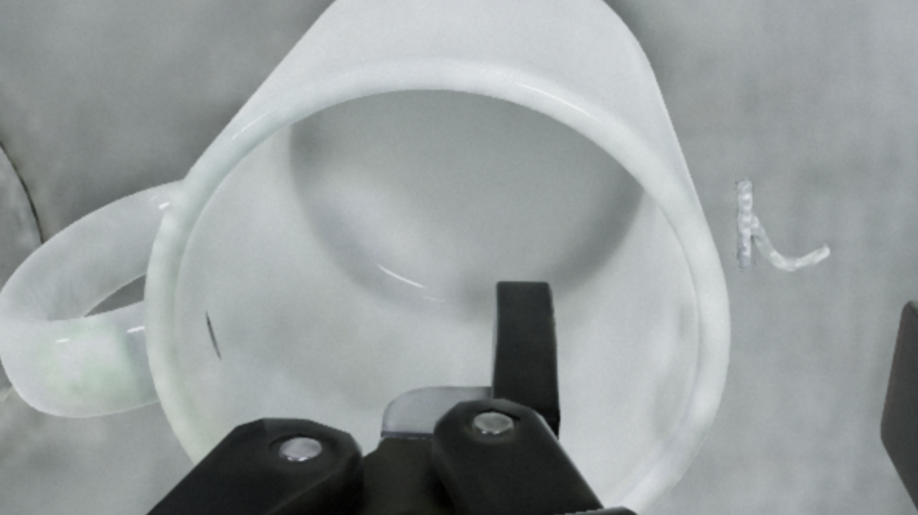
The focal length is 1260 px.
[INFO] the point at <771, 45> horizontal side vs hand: Right
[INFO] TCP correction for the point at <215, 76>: Left: 9.2 centimeters and up: 1.0 centimeters
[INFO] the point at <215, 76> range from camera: 27.2 centimeters
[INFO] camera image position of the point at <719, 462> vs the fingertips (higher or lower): Lower
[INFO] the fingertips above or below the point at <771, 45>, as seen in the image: Below
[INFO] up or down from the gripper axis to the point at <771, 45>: Up
